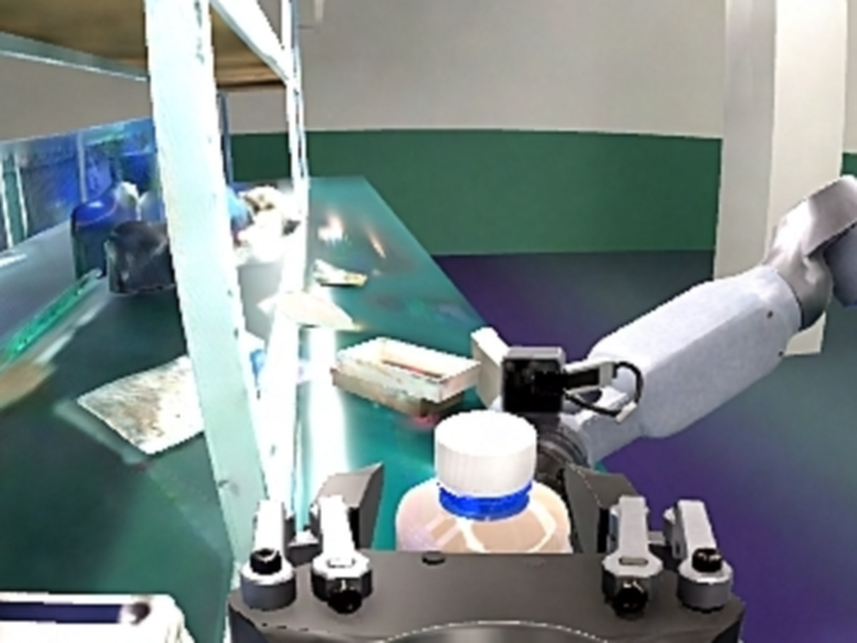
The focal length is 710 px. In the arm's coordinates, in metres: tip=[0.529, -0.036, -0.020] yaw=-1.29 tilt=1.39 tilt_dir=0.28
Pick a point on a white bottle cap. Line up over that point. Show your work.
White bottle cap: at (479, 445)
Where the gripper would land: (472, 537)
Error right in the image ~ 0.001 m
Error up in the image ~ 0.012 m
Image right, in the arm's axes = (cos(yaw), sin(yaw)) = (cos(-1.29), sin(-1.29)) = (0.277, -0.961)
Image up, in the arm's axes = (-sin(yaw), cos(yaw)) = (0.961, 0.277)
Move = error right * image right + error up * image up = 0.001 * (0.277, -0.961) + 0.012 * (0.961, 0.277) = (0.012, 0.002) m
New position = tip + move = (0.529, -0.036) + (0.012, 0.002) = (0.541, -0.034) m
Distance to move = sqrt(0.012**2 + 0.002**2) = 0.012 m
Lined up already (within 0.02 m)? 0.012 < 0.02, so yes
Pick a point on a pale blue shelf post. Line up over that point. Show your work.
Pale blue shelf post: at (200, 268)
Where the gripper would land: (472, 537)
Error right in the image ~ -0.180 m
Error up in the image ~ 0.240 m
Image right, in the arm's axes = (cos(yaw), sin(yaw)) = (cos(-1.29), sin(-1.29)) = (0.277, -0.961)
Image up, in the arm's axes = (-sin(yaw), cos(yaw)) = (0.961, 0.277)
Move = error right * image right + error up * image up = -0.180 * (0.277, -0.961) + 0.240 * (0.961, 0.277) = (0.181, 0.239) m
New position = tip + move = (0.529, -0.036) + (0.181, 0.239) = (0.710, 0.203) m
Distance to move = sqrt(0.181**2 + 0.239**2) = 0.300 m
Lined up already (within 0.02 m)? 0.300 >= 0.02, so no
